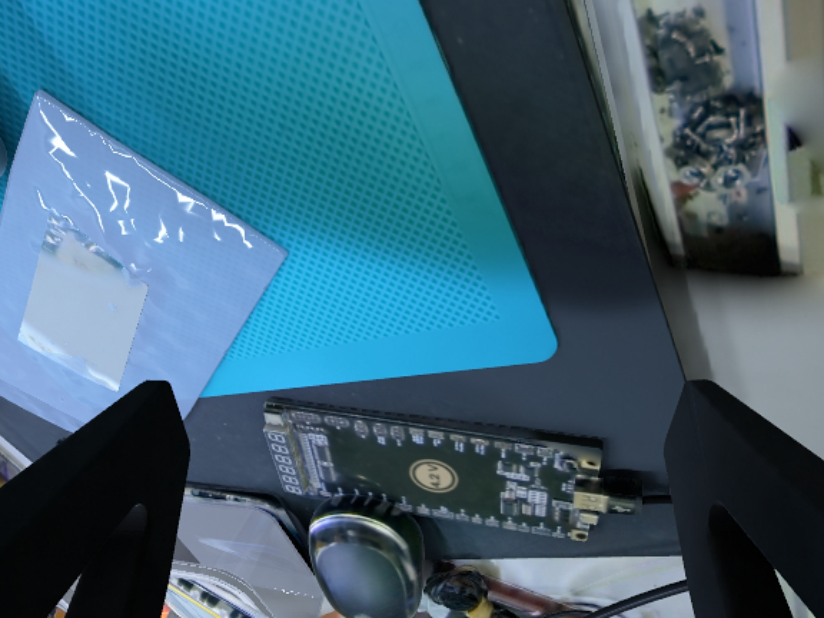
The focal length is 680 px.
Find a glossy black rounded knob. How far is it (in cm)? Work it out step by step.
Pixel: (345, 547)
Opposite edges: (310, 556), (424, 556)
Apparent size = 424 − 310 = 114 px
Real size ≈ 5.5 cm
Depth = focal length × real size ÷ apparent size = 680 × 5.5 ÷ 114 = 32.8 cm
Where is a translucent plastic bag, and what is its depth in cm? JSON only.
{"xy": [123, 273], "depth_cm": 24.7}
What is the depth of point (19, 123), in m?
0.22
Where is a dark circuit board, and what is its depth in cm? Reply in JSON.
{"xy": [574, 498], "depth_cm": 27.3}
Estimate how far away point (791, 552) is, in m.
0.06
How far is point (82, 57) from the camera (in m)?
0.20
